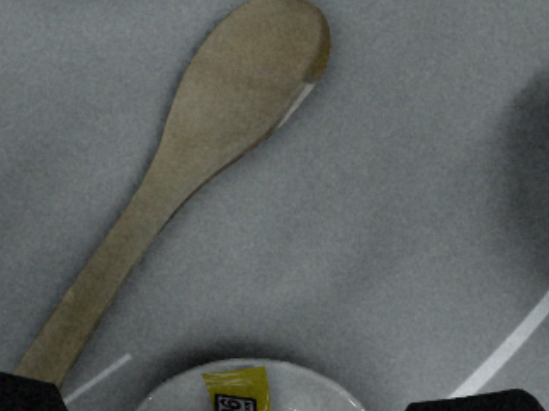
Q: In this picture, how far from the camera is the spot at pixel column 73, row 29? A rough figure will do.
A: Approx. 20 cm
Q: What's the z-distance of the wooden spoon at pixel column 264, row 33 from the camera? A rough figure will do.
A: Approx. 20 cm
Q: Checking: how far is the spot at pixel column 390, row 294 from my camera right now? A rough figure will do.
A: Approx. 19 cm
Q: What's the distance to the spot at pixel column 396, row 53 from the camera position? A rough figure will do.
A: Approx. 20 cm
